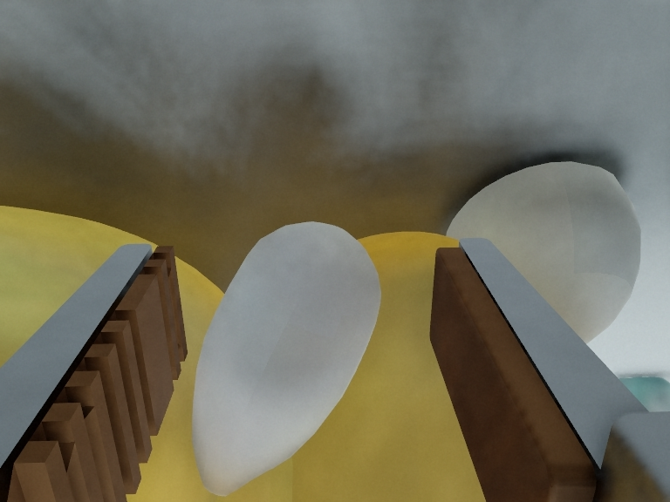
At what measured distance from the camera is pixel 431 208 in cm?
12.3

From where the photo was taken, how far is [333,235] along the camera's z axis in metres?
0.070

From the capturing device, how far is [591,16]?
0.077 metres

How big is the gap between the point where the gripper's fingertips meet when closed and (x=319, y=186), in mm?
44

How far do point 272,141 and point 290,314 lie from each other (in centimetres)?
4.4

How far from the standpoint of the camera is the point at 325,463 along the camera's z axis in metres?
0.081

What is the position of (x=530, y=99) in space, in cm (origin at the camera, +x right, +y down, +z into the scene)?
(3.3, -2.5, 9.2)

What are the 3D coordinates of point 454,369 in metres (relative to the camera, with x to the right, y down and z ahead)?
(0.014, 0.014, 0.063)

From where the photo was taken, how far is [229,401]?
72 mm

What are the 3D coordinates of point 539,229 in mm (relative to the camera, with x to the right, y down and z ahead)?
(37, -4, 101)

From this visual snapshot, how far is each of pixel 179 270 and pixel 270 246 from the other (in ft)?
0.166

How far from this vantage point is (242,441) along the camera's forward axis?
7.5 cm

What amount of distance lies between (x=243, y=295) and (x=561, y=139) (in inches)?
2.67

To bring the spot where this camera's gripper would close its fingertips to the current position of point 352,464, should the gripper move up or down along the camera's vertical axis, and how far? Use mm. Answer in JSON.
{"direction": "down", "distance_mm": 25}

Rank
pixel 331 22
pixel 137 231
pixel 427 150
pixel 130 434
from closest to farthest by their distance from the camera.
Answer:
pixel 130 434 → pixel 331 22 → pixel 427 150 → pixel 137 231

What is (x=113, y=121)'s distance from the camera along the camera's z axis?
9.3 cm

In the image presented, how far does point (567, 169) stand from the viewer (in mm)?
103

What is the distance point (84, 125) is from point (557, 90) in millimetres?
79

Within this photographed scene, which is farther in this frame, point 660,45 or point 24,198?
point 24,198

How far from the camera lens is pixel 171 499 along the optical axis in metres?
0.081

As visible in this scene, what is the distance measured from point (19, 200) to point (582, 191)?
4.38 inches

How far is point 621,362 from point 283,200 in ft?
0.701

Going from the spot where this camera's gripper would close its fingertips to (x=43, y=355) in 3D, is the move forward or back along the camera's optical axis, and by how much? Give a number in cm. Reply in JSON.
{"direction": "back", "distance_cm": 2.6}

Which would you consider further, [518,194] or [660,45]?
[518,194]

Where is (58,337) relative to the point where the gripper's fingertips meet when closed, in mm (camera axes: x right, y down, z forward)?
(-22, 2, -23)

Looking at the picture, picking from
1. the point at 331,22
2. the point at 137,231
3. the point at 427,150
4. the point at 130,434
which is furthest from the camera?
the point at 137,231
